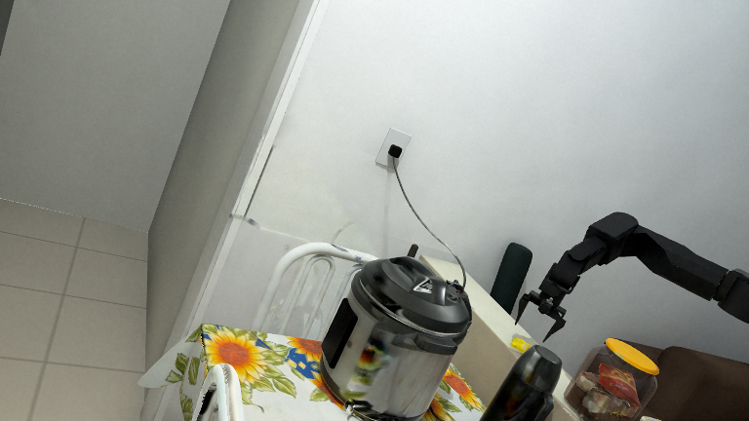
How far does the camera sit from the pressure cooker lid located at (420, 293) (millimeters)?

roughly 1096 mm

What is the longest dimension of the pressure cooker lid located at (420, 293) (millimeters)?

roughly 260 mm

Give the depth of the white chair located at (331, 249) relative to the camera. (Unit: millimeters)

roughly 1400 mm

